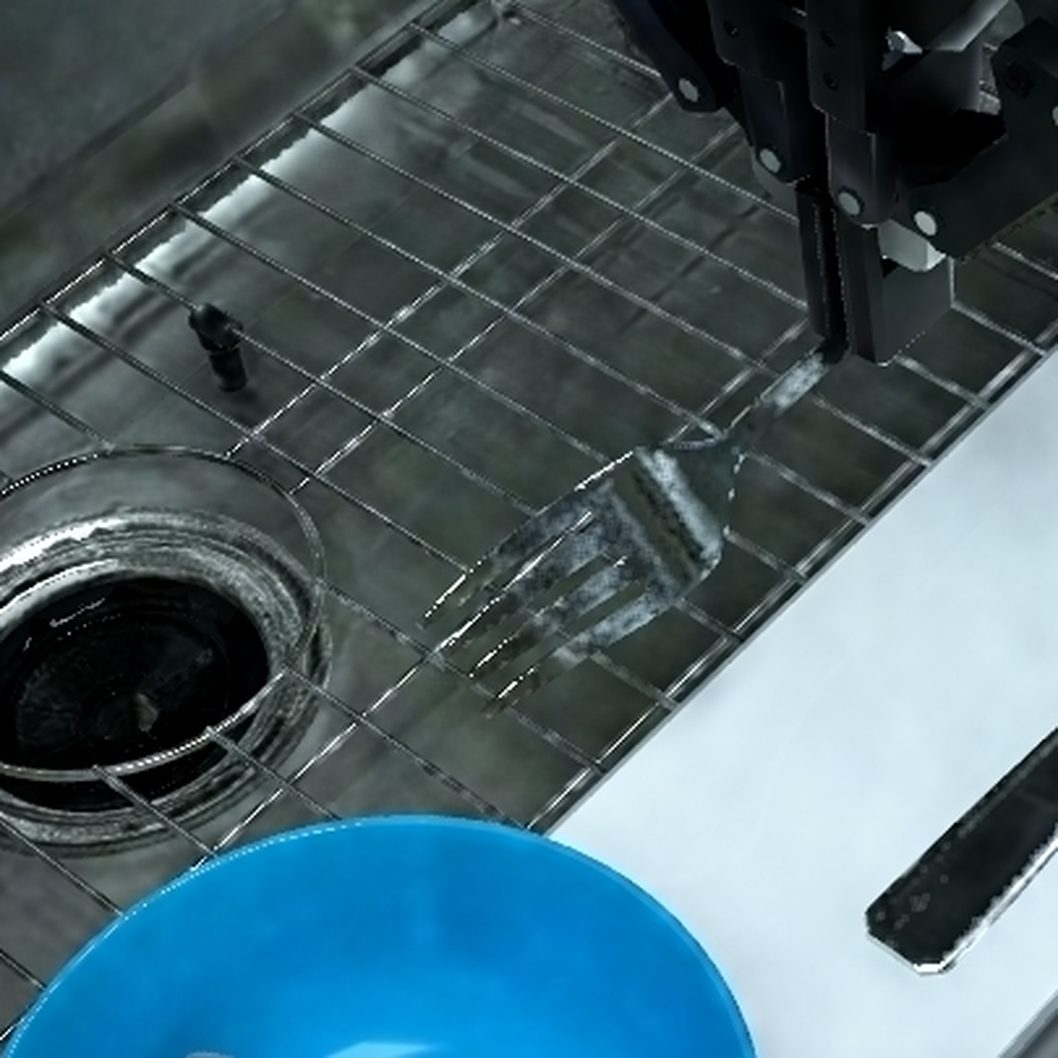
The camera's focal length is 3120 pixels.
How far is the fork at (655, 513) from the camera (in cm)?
52.7
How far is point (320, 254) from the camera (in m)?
0.988
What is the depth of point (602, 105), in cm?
102.4
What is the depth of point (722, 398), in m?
0.898
